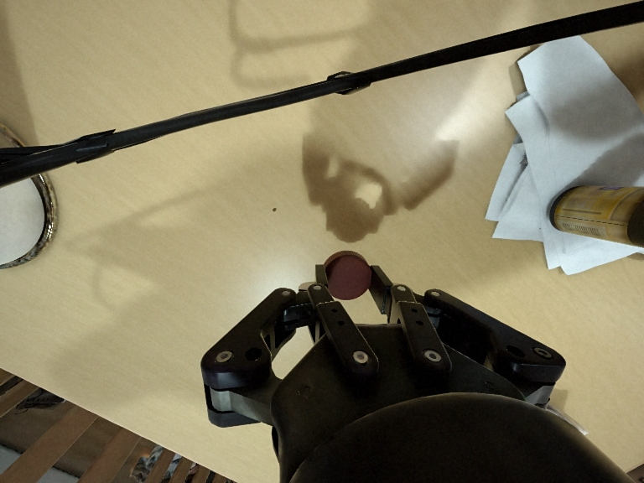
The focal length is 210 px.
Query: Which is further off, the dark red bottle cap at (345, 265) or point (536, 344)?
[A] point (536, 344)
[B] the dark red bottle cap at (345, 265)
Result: [B]
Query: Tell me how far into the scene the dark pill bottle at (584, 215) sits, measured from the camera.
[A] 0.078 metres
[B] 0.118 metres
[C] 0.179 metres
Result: [C]
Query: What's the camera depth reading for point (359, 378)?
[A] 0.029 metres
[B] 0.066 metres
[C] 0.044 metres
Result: [B]
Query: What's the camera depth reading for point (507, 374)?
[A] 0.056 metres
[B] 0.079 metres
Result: [B]
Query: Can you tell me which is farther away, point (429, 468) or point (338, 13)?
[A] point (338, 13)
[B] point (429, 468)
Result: [A]
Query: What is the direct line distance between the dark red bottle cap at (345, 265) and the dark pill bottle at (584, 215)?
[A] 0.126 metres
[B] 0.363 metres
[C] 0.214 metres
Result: [C]
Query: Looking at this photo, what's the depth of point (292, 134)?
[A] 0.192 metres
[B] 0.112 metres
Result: [A]
